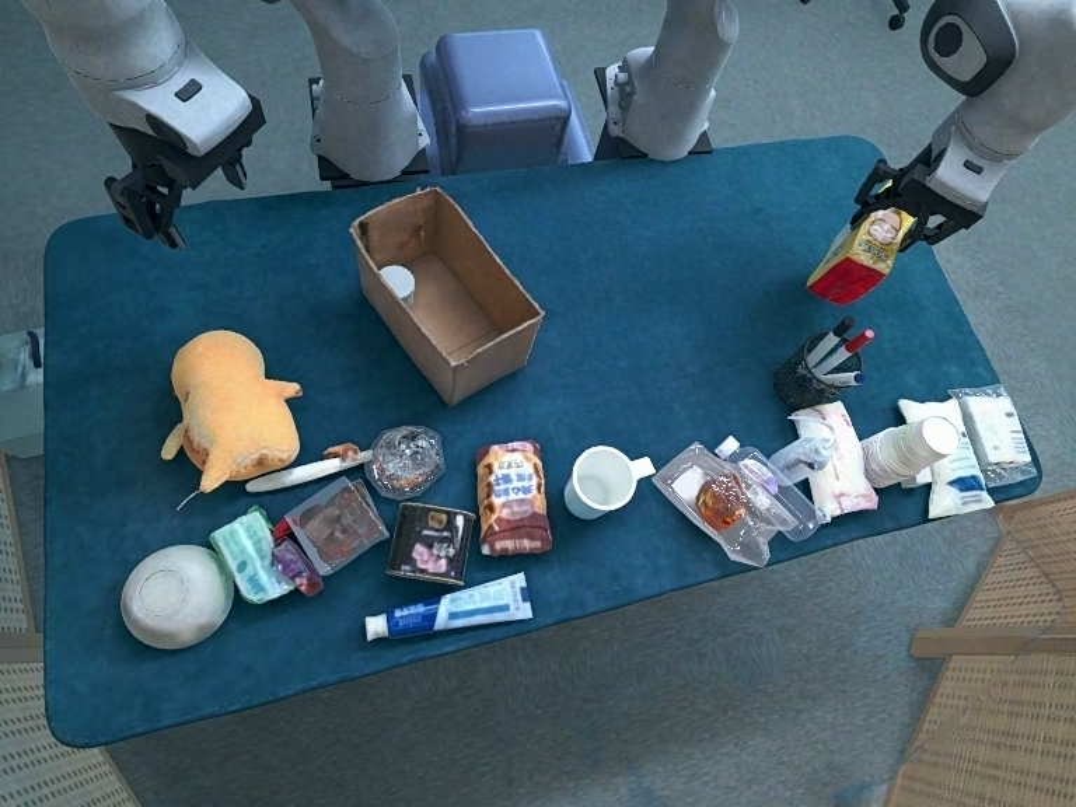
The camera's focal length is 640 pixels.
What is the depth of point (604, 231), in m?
1.048
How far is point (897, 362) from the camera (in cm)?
103.9
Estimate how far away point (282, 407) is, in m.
0.794
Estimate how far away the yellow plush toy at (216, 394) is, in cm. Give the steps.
Real span ~ 18.6 cm
Edges: (194, 338), (250, 477)
Span in the image = sqrt((250 - 194)**2 + (477 - 338)**2) = 150 px
Distance = focal length * real span / span in the image = 640 * 18.6 / 150 = 79.4 cm
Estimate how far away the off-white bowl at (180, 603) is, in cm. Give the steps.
Real span ~ 11.2 cm
Edges: (142, 561), (212, 631)
Span in the image = sqrt((212 - 142)**2 + (631 - 561)**2) = 99 px
Distance = focal length * real span / span in the image = 640 * 11.2 / 99 = 72.4 cm
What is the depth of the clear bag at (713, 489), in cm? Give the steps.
Real span ~ 16.4 cm
Edges: (679, 455), (767, 544)
Span in the image = sqrt((767 - 679)**2 + (544 - 455)**2) = 125 px
Distance = focal length * real span / span in the image = 640 * 16.4 / 125 = 84.0 cm
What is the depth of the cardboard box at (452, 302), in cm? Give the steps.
Real span ~ 27.9 cm
Edges: (376, 207), (508, 373)
Span in the image = sqrt((508 - 376)**2 + (373 - 207)**2) = 212 px
Distance = focal length * real span / span in the image = 640 * 27.9 / 212 = 84.2 cm
